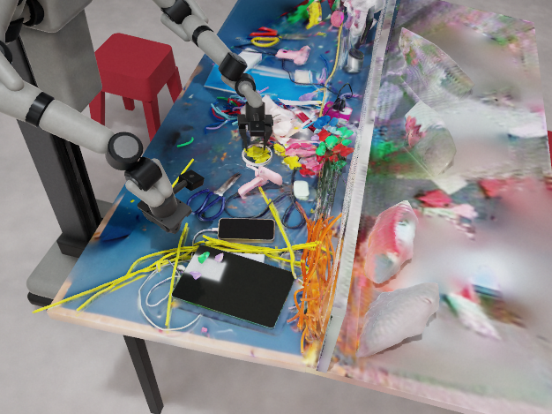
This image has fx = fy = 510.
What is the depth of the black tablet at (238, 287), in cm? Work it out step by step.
Actual size: about 25.6 cm
Endpoints: (184, 270), (285, 302)
Size in the image = sqrt((285 - 184)^2 + (302 - 270)^2) = 106 px
Distance = focal length * actual size / size in the image = 510 * 25.6 / 106 = 123.2 cm
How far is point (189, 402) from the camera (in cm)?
188.4
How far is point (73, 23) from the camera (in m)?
1.321
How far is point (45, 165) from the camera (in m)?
1.664
